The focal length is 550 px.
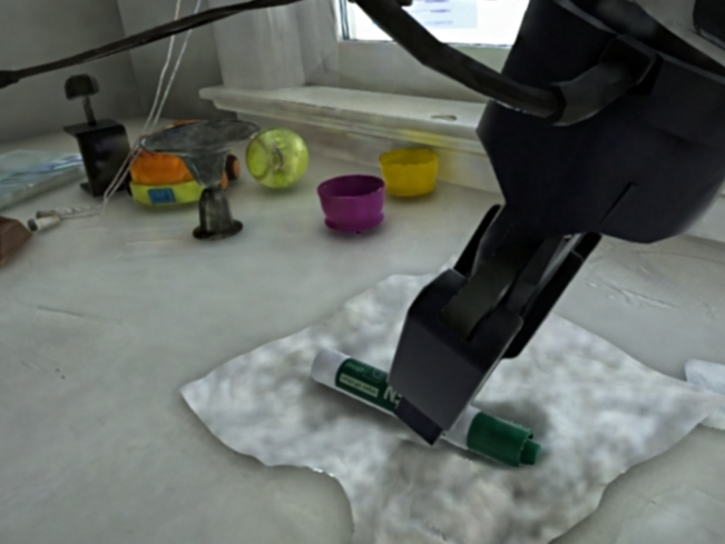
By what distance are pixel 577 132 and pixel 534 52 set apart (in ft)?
0.084

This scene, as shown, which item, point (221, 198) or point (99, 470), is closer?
point (99, 470)

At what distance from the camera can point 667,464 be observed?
0.237 metres

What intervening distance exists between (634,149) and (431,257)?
0.294 meters

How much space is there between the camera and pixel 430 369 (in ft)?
0.531

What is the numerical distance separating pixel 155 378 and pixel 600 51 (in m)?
0.288

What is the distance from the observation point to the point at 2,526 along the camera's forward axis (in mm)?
252

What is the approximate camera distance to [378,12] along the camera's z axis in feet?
0.248

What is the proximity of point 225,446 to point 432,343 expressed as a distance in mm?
162

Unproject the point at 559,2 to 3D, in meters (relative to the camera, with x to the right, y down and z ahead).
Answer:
(0.050, -0.068, 0.128)

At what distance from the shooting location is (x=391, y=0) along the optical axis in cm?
7.6

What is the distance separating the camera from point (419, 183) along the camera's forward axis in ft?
1.701

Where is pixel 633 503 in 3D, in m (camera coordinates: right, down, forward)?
(0.110, 0.092, 0.223)

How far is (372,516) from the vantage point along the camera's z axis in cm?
20.6

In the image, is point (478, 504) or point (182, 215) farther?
point (182, 215)

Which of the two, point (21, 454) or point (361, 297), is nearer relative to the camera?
point (21, 454)

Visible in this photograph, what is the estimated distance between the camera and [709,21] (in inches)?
3.43
